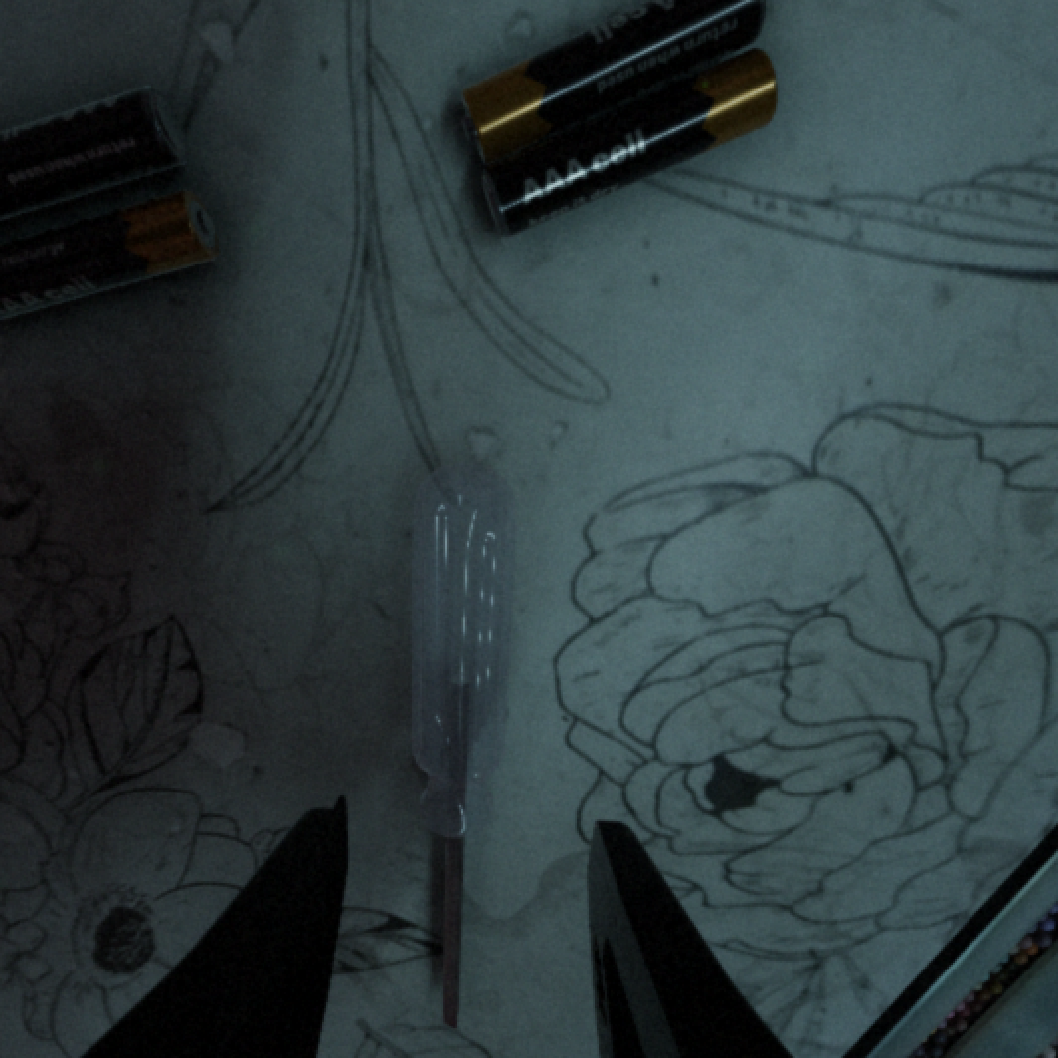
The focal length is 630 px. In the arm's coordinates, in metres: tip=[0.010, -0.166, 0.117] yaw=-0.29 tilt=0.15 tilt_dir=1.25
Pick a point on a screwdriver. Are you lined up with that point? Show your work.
Screwdriver: at (452, 675)
Going straight down, the gripper lands at: (470, 748)
Gap right in the picture: about -0.004 m
Gap up in the picture: about 0.017 m
Picture right, in the arm's axes = (cos(yaw), sin(yaw)) = (cos(-0.29), sin(-0.29)) = (0.958, -0.286)
Picture up, in the arm's axes = (-sin(yaw), cos(yaw)) = (0.286, 0.958)
Move = gap right * picture right + gap up * picture up = -0.004 * (0.958, -0.286) + 0.017 * (0.286, 0.958) = (0.001, 0.017) m
Target = tip + move = (0.010, -0.166) + (0.001, 0.017) = (0.011, -0.149) m
Length of the move = sqrt(0.001^2 + 0.017^2) = 0.017 m
Lined up (within 0.02 m)? 0.017 < 0.02, so yes
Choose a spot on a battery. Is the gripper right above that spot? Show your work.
Battery: at (681, 18)
Going straight down, the gripper lands at: (470, 748)
Gap right in the picture: about 0.025 m
Gap up in the picture: about 0.116 m
Picture right, in the arm's axes = (cos(yaw), sin(yaw)) = (cos(-0.29), sin(-0.29)) = (0.958, -0.286)
Picture up, in the arm's axes = (-sin(yaw), cos(yaw)) = (0.286, 0.958)
Move = gap right * picture right + gap up * picture up = 0.025 * (0.958, -0.286) + 0.116 * (0.286, 0.958) = (0.057, 0.104) m
Target = tip + move = (0.010, -0.166) + (0.057, 0.104) = (0.067, -0.062) m
Length of the move = sqrt(0.057^2 + 0.104^2) = 0.119 m
Lined up (within 0.02 m)? 0.119 >= 0.02, so no
